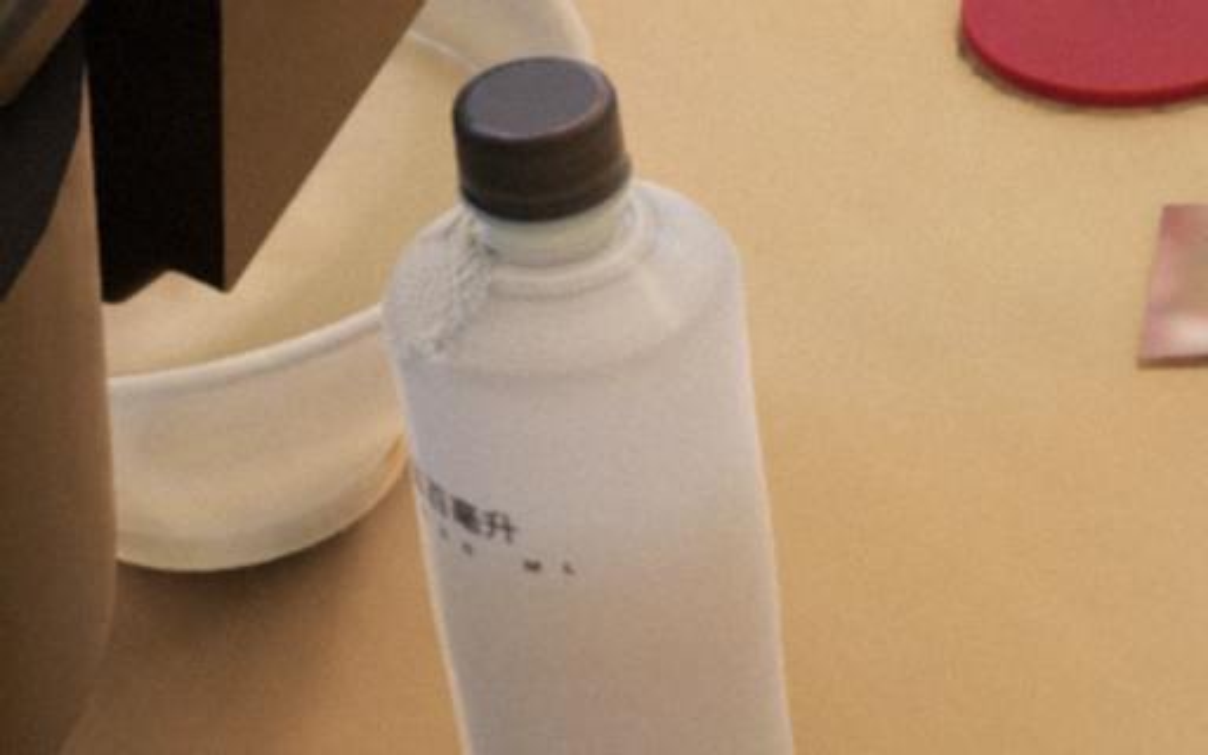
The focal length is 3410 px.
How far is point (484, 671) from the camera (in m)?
0.628
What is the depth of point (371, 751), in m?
0.731
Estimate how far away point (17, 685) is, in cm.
32.8
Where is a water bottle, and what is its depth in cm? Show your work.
Pixel: (562, 465)
Edges: (413, 488), (761, 448)
Size in the image = sqrt((761 - 413)^2 + (488 - 448)^2) = 350 px
Real size: about 6.3 cm
Distance = focal length * real size / size in the image = 3410 * 6.3 / 350 = 61.4 cm
